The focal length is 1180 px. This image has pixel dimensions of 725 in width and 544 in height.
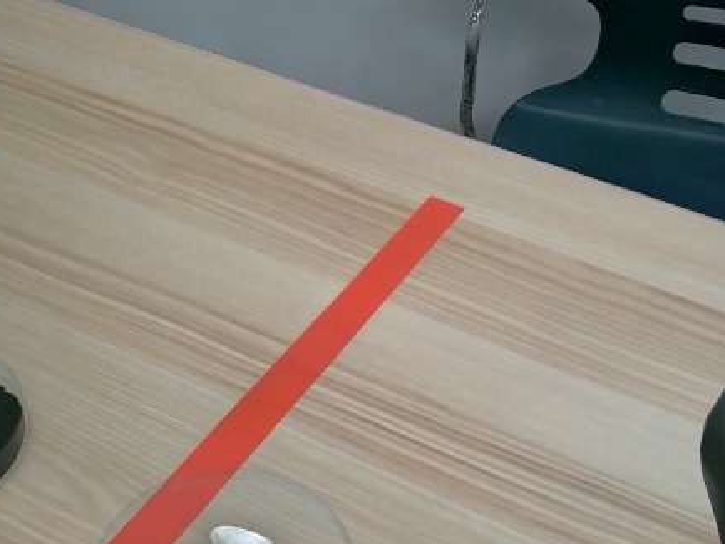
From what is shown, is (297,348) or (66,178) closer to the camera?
(297,348)

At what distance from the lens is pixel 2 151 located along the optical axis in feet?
2.032

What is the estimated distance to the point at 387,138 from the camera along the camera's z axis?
654mm

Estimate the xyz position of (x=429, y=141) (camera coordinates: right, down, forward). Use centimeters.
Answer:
(3.7, -7.3, 65.4)

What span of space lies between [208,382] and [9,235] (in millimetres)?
141

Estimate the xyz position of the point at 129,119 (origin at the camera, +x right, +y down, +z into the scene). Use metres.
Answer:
(-0.129, -0.085, 0.652)

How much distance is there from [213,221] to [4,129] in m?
0.141

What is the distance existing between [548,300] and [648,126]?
78.6cm

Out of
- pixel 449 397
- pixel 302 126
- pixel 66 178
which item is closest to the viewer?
pixel 449 397

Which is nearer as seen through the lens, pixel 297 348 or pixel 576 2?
pixel 297 348

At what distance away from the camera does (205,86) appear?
0.686m

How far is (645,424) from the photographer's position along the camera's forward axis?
49.2 cm

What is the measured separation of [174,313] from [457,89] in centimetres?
96.5

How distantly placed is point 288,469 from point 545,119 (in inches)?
35.41

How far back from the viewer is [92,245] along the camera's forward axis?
562mm

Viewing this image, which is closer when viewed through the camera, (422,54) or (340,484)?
(340,484)

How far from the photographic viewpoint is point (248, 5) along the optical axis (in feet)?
4.314

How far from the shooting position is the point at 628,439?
484mm

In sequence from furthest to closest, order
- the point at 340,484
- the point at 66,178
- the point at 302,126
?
the point at 302,126 → the point at 66,178 → the point at 340,484

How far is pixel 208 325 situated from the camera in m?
0.522

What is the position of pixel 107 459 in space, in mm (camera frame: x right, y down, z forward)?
(-99, 73, 457)

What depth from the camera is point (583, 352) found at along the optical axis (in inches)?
20.65

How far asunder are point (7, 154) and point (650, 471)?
364 millimetres
